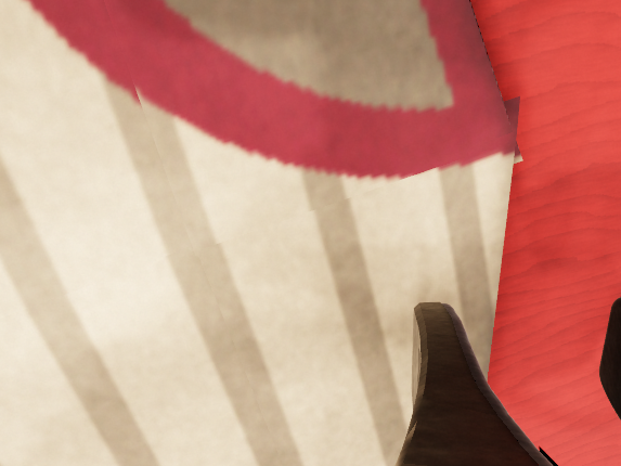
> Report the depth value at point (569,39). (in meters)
0.117
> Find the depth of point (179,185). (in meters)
0.102
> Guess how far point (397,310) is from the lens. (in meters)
0.126
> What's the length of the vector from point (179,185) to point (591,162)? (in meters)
0.091
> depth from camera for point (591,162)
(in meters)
0.131
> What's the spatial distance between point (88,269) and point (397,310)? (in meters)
0.064
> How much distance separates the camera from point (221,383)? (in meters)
0.121
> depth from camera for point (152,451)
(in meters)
0.122
